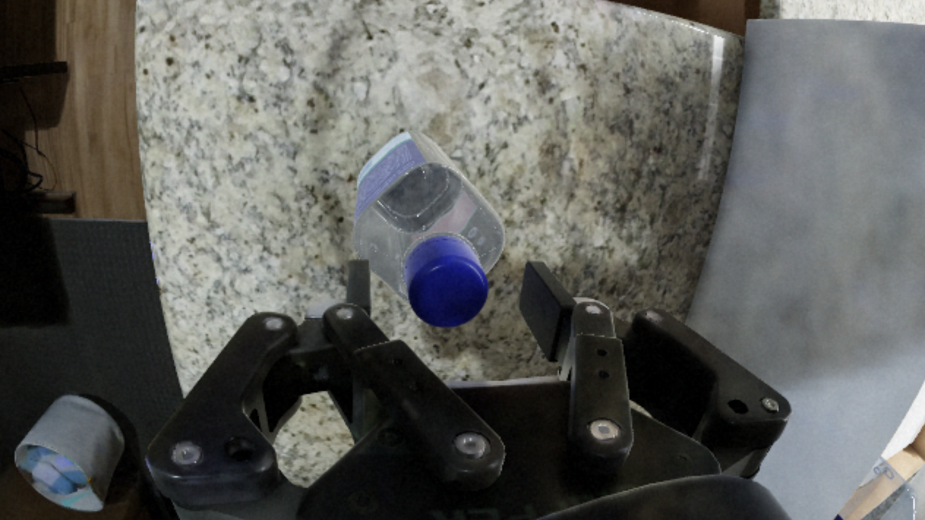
### left shift needed to align gripper with the bottle located at (x=385, y=232)? Yes or no?
yes

### What's the planar correction from the current tool axis to the surface at (x=766, y=40) in mm? Positive means right and up.
(+310, +132)

### Q: fingertip offset to the surface at (x=701, y=88) in gripper frame in mm? Positive means right and up and forward.
(+257, +80, +170)

### If I'm looking through this camera, how far away is the bottle located at (x=385, y=232) in mm?
196

### Before approaching the surface at (x=227, y=110), how far must I move horizontally and vertically to be lined up in mm? Use signs: + is right and up.
(-131, +52)

